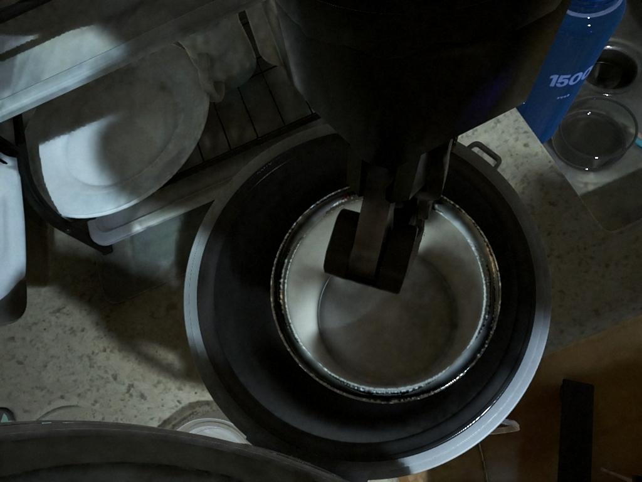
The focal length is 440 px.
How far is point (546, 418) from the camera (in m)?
1.205
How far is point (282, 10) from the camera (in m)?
0.102
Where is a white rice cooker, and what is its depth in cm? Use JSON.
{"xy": [165, 456], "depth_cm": 24.3}
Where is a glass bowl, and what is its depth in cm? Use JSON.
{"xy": [585, 130], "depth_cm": 70.9}
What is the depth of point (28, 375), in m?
0.568
